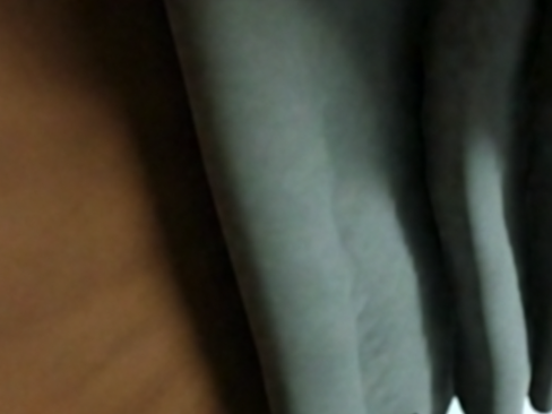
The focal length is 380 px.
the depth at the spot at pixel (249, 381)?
7.8 cm.
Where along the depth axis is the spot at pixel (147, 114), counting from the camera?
5.9 cm.
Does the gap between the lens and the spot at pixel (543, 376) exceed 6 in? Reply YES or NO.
NO.
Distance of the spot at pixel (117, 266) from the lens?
5.6 cm.
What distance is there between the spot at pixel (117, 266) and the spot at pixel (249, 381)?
3.9 cm.
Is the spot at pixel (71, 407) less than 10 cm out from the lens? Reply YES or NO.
YES.
